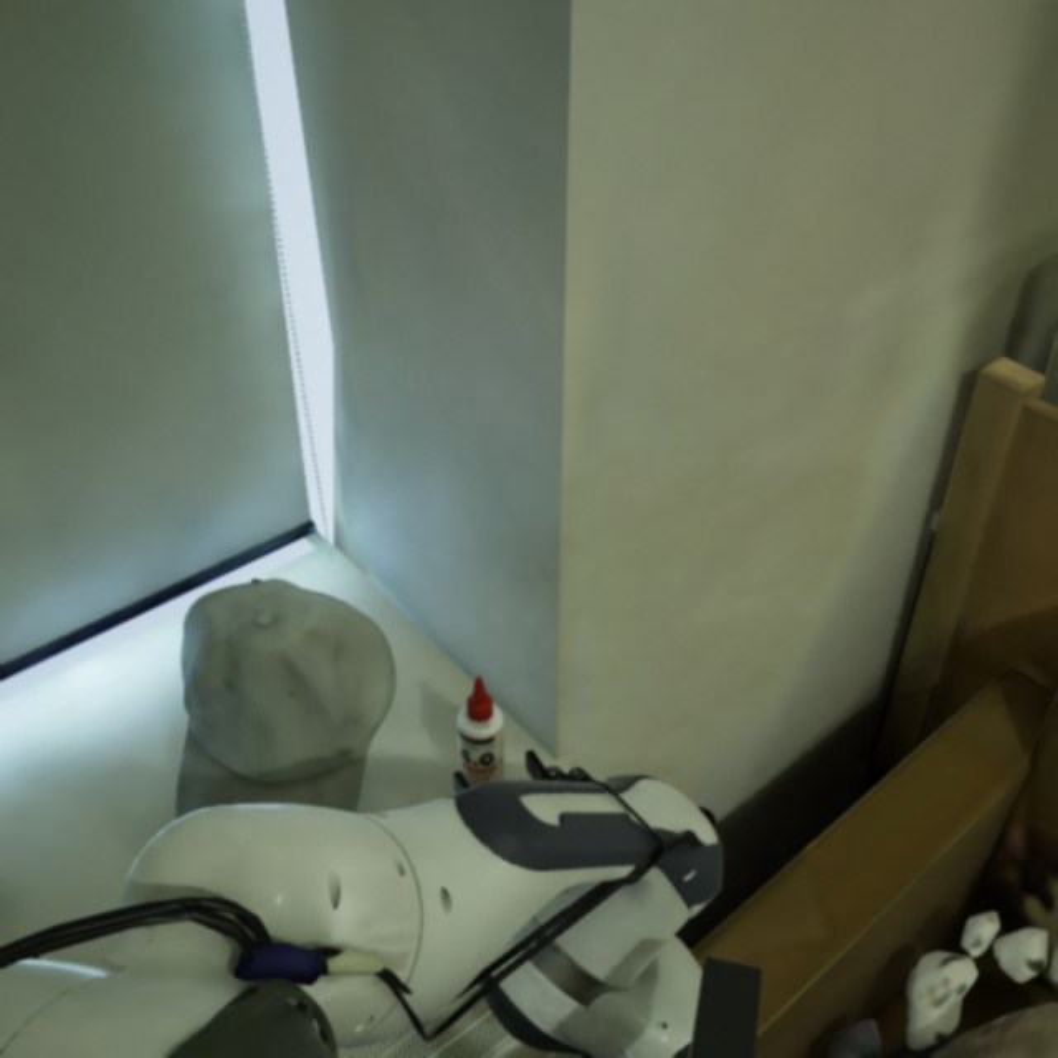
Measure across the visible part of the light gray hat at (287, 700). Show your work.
True span ≈ 18.1 cm
Edges: (183, 697), (391, 704)
Span in the image = √((391 - 183)² + (704 - 697)²) = 208 px
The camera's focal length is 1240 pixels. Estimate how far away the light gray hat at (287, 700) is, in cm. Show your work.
Distance = focal length × true span / span in the image = 1240 × 18.1 / 208 = 107.9 cm
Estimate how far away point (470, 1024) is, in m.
1.19
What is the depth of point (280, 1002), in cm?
46.6
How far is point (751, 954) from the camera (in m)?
1.16
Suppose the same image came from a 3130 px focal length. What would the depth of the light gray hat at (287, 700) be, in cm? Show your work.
Distance = focal length × true span / span in the image = 3130 × 18.1 / 208 = 272.4 cm
